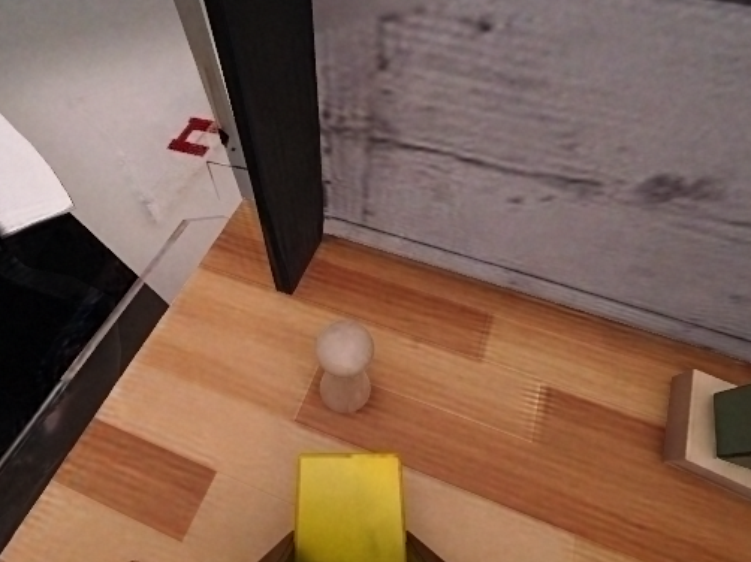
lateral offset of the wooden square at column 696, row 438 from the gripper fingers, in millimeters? That's 146 mm right.
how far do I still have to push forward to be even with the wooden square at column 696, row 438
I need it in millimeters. About 46 mm.
